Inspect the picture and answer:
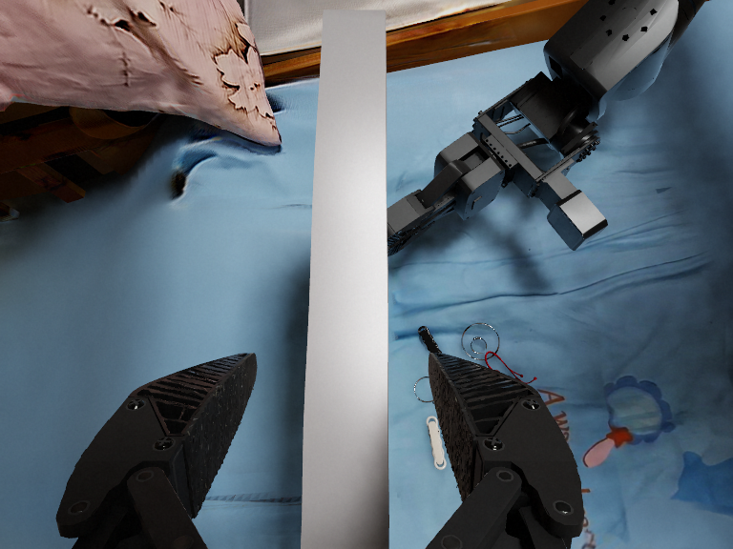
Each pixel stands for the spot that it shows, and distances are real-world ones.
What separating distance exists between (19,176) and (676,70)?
1479mm

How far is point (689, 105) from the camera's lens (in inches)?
24.32

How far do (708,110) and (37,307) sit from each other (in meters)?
1.10

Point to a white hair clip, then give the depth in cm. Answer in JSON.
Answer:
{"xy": [436, 450], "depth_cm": 53.5}

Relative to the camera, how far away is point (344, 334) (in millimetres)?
239

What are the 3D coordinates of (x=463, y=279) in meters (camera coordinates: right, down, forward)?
(0.124, 0.007, 0.611)

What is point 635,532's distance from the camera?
46.2 centimetres

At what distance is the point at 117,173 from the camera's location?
902 millimetres

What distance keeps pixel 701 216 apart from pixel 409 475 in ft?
1.49

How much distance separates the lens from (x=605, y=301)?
1.797ft

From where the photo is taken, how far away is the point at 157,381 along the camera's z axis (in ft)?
0.52

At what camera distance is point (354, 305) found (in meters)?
0.24

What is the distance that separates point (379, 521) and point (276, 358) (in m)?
0.39

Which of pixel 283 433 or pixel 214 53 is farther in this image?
pixel 214 53

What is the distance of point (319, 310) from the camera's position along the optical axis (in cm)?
24.2

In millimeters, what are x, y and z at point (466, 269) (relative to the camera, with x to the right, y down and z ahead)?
(128, -7, 613)

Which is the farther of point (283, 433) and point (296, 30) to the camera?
point (296, 30)

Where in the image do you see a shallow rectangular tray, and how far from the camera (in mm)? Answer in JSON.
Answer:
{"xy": [354, 53], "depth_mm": 282}

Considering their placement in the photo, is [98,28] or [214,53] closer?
[98,28]
